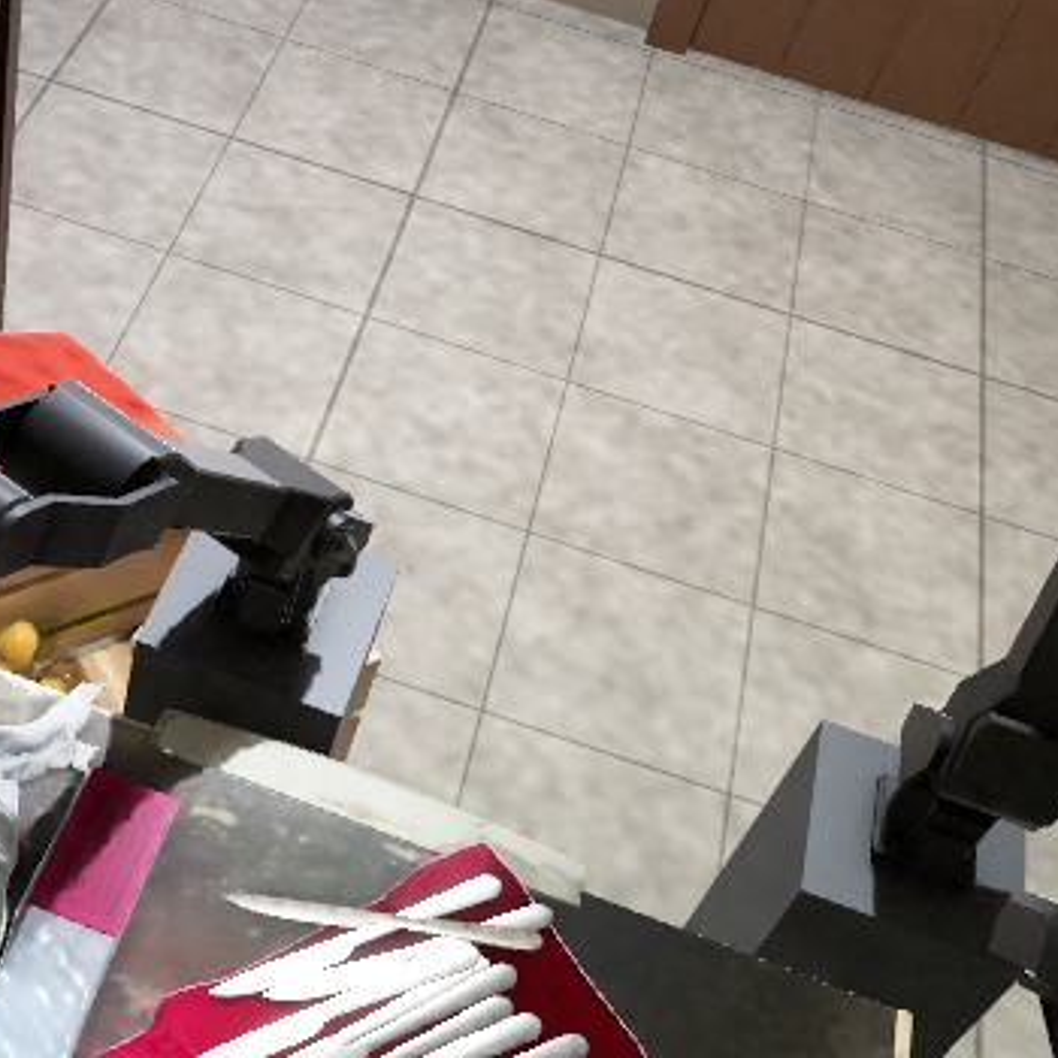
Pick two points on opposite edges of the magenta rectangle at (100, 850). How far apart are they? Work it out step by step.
True size ~ 5.2 cm
Edge pixels: (61, 832), (144, 870)
Size in the image = sqrt((144 - 61)**2 + (870 - 832)**2) = 91 px
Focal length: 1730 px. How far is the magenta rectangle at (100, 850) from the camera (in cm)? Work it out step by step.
Distance from the camera = focal length * true size / size in the image = 1730 * 5.2 / 91 = 98.9 cm
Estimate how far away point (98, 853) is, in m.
0.970
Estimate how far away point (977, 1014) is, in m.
1.087
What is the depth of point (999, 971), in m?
1.054
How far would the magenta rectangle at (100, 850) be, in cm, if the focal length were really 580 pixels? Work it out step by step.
Distance from the camera = focal length * true size / size in the image = 580 * 5.2 / 91 = 33.1 cm
